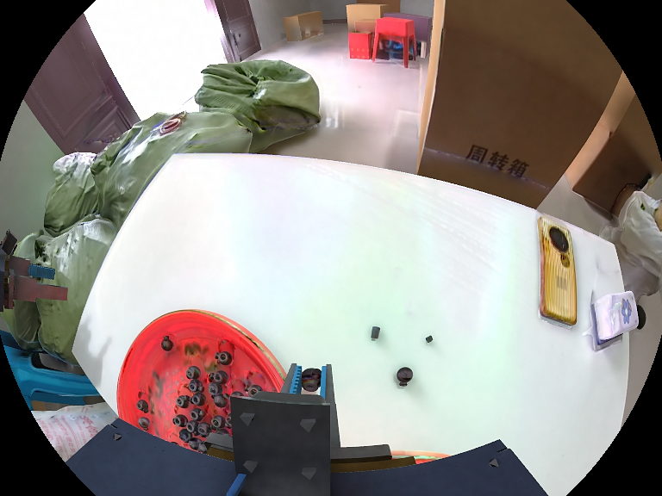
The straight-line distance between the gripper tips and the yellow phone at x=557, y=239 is 38.4 centimetres.
